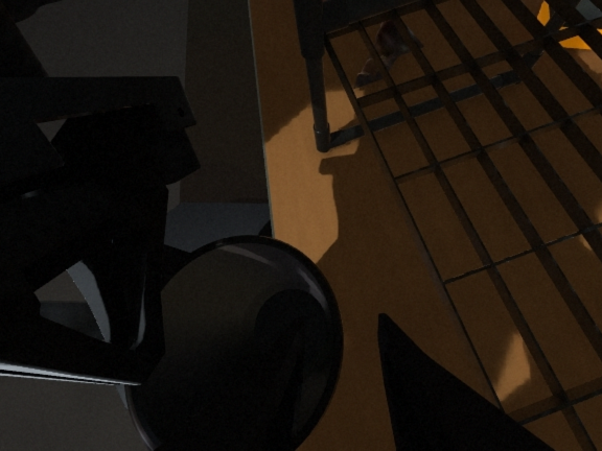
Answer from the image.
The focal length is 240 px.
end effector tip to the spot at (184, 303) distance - 84 millimeters
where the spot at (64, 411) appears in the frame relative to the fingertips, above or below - below
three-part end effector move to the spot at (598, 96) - right by 152 millimeters, up by 96 millimeters, forward by 78 millimeters
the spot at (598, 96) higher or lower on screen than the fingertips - higher
